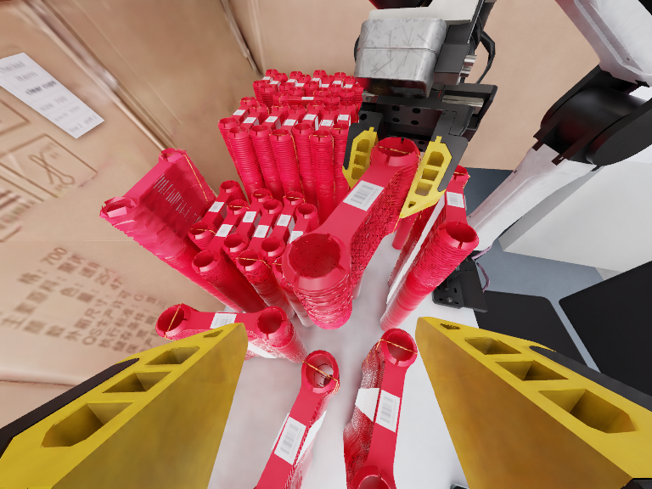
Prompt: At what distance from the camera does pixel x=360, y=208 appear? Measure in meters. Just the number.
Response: 0.125

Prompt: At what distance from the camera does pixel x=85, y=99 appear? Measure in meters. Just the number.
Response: 0.296

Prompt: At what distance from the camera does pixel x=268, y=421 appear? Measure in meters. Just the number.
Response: 0.361

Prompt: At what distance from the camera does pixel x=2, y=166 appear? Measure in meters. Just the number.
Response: 0.233

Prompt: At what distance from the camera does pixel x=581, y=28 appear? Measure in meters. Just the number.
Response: 0.189

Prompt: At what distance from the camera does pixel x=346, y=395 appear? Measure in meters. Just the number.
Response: 0.385

